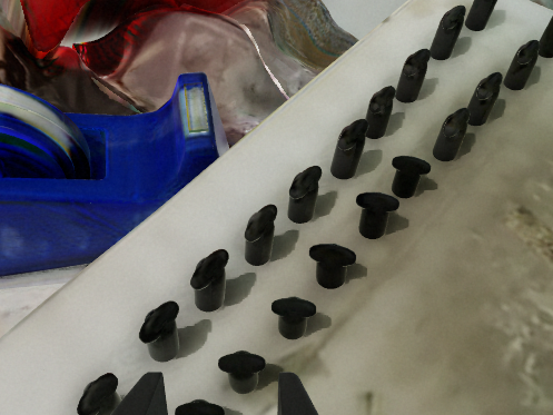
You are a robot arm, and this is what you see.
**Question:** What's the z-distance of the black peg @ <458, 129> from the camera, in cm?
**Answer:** It's roughly 21.6 cm from the lens.

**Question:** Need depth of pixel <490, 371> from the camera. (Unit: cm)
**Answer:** Depth: 18.0 cm.

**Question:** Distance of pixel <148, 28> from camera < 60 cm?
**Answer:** Yes

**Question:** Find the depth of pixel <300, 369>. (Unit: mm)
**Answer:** Maybe 179 mm.

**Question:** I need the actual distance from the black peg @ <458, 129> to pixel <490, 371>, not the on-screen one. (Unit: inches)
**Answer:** Best guess: 3.5 in.

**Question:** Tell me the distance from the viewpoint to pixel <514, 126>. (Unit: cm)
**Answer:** I'd estimate 24.0 cm.

